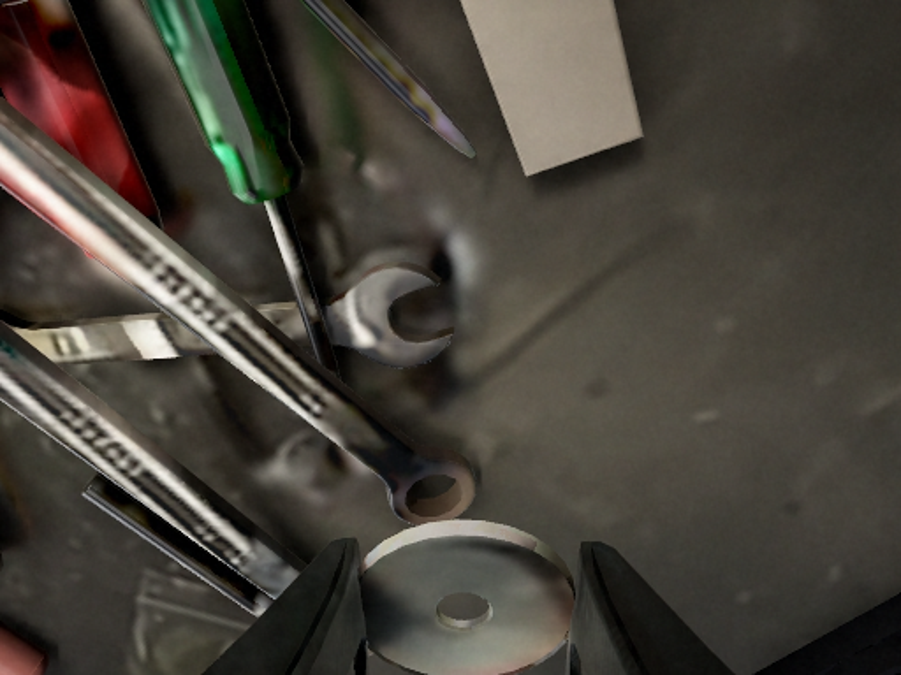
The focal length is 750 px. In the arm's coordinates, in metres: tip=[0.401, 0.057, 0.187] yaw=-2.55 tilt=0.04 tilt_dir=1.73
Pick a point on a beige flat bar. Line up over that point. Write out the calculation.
Beige flat bar: at (560, 120)
Where the gripper would land: (469, 280)
Offset right in the picture ≈ 0.018 m
Offset up in the picture ≈ 0.040 m
Picture right, in the arm's axes = (cos(yaw), sin(yaw)) = (cos(-2.55), sin(-2.55)) = (-0.830, -0.558)
Picture up, in the arm's axes = (-sin(yaw), cos(yaw)) = (0.558, -0.830)
Move = offset right · picture right + offset up · picture up = 0.018 · (-0.830, -0.558) + 0.040 · (0.558, -0.830) = (0.007, -0.043) m
Goal = tip + move = (0.401, 0.057) + (0.007, -0.043) = (0.408, 0.014) m
Distance to move = √(0.007² + (-0.043)²) = 0.044 m
Lined up before moving (within 0.02 m)? 0.044 ≥ 0.02, so no
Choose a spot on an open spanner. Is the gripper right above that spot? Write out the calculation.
Open spanner: at (349, 319)
Where the gripper would land: (469, 280)
Offset right in the picture ≈ -0.029 m
Offset up in the picture ≈ -0.008 m
Picture right, in the arm's axes = (cos(yaw), sin(yaw)) = (cos(-2.55), sin(-2.55)) = (-0.830, -0.558)
Picture up, in the arm's axes = (-sin(yaw), cos(yaw)) = (0.558, -0.830)
Move = offset right · picture right + offset up · picture up = -0.029 · (-0.830, -0.558) + (-0.008) · (0.558, -0.830) = (0.020, 0.023) m
Goal = tip + move = (0.401, 0.057) + (0.020, 0.023) = (0.421, 0.080) m
Distance to move = √(0.020² + 0.023²) = 0.030 m
Lined up (within 0.02 m)? 0.030 ≥ 0.02, so no
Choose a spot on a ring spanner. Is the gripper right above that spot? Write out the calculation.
Ring spanner: at (252, 350)
Where the gripper would land: (469, 280)
Offset right in the picture ≈ -0.048 m
Offset up in the picture ≈ -0.006 m
Picture right, in the arm's axes = (cos(yaw), sin(yaw)) = (cos(-2.55), sin(-2.55)) = (-0.830, -0.558)
Picture up, in the arm's axes = (-sin(yaw), cos(yaw)) = (0.558, -0.830)
Move = offset right · picture right + offset up · picture up = -0.048 · (-0.830, -0.558) + (-0.006) · (0.558, -0.830) = (0.036, 0.032) m
Goal = tip + move = (0.401, 0.057) + (0.036, 0.032) = (0.437, 0.089) m
Distance to move = √(0.036² + 0.032²) = 0.048 m
Lined up (within 0.02 m)? 0.048 ≥ 0.02, so no
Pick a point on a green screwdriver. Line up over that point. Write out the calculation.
Green screwdriver: at (205, 58)
Where the gripper would land: (469, 280)
Offset right in the picture ≈ -0.051 m
Offset up in the picture ≈ 0.053 m
Picture right, in the arm's axes = (cos(yaw), sin(yaw)) = (cos(-2.55), sin(-2.55)) = (-0.830, -0.558)
Picture up, in the arm's axes = (-sin(yaw), cos(yaw)) = (0.558, -0.830)
Move = offset right · picture right + offset up · picture up = -0.051 · (-0.830, -0.558) + 0.053 · (0.558, -0.830) = (0.072, -0.016) m
Goal = tip + move = (0.401, 0.057) + (0.072, -0.016) = (0.473, 0.041) m
Distance to move = √(0.072² + (-0.016)²) = 0.074 m
Lined up before moving (within 0.02 m)? 0.074 ≥ 0.02, so no
